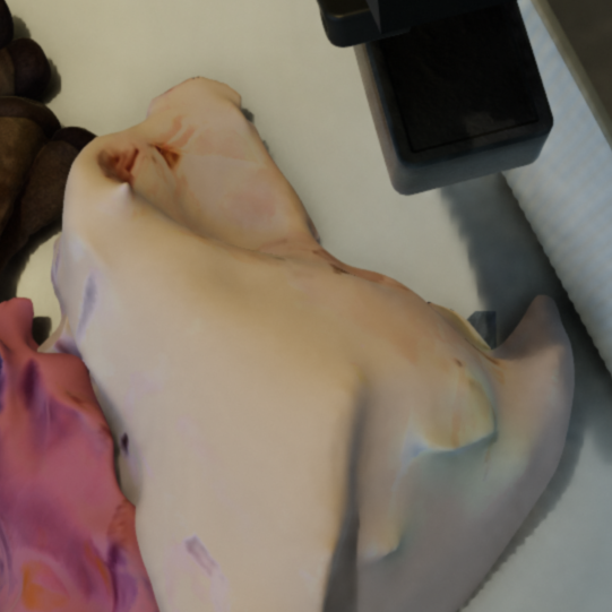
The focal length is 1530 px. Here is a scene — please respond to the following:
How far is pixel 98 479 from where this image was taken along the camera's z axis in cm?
64.0

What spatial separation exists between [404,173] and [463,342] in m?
0.20

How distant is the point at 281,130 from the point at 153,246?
0.435ft

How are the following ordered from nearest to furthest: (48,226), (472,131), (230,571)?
(472,131) → (230,571) → (48,226)

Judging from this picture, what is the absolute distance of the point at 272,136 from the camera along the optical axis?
74.1 centimetres

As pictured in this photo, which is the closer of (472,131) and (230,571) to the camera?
(472,131)

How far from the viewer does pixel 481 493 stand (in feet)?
2.15

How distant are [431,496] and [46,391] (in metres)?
0.17

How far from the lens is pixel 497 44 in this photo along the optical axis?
0.49 m

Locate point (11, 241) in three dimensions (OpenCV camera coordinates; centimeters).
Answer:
(-13.5, -3.0, 69.9)

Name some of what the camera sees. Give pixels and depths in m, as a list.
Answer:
- pale pink cloth [206,333]: 0.618 m

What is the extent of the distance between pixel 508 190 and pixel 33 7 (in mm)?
245

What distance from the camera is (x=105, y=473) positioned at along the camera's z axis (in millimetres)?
640

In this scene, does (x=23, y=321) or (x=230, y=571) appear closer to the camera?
(x=230, y=571)

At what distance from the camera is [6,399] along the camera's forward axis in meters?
0.66

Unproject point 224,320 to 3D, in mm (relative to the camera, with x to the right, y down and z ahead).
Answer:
(-33, 6, 619)

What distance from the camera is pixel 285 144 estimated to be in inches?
29.19

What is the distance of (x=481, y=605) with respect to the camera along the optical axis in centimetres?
71.2
